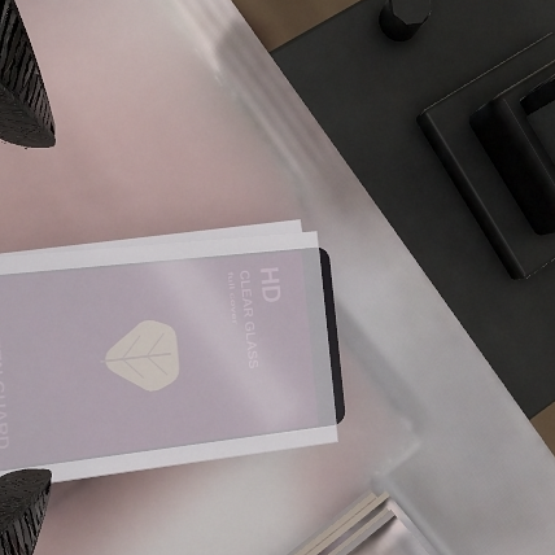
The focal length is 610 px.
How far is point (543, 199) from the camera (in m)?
0.711
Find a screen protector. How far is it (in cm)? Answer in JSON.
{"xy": [330, 297], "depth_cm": 25.3}
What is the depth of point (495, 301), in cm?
78.9
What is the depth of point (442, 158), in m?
0.772
